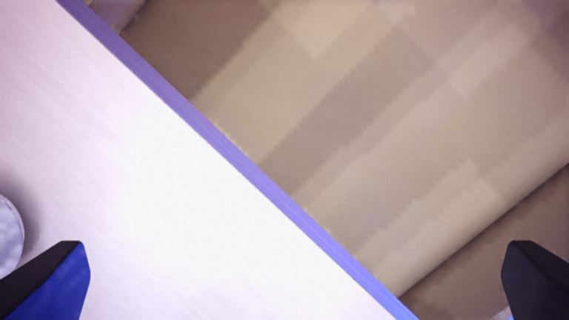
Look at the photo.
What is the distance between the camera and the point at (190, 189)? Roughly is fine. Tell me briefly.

Its depth is about 22 centimetres.

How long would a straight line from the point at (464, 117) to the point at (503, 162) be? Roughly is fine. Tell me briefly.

Estimated: 5 centimetres.

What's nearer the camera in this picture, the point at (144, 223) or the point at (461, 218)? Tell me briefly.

I'd say the point at (144, 223).

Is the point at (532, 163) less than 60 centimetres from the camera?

Yep

